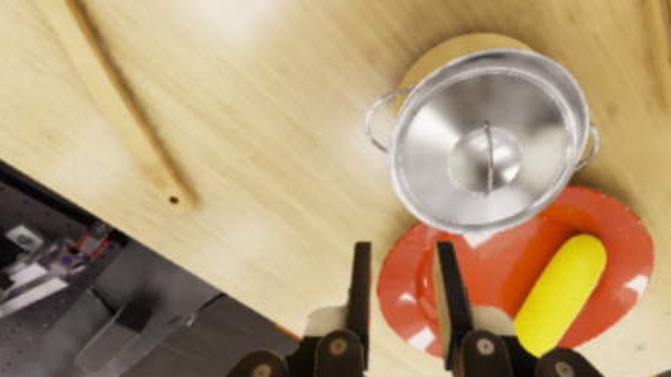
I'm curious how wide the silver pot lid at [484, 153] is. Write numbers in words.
Twelve centimetres.
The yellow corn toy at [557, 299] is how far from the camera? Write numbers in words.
Thirty-two centimetres.
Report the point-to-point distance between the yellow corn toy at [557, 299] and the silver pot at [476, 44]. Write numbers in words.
Twenty-five centimetres.
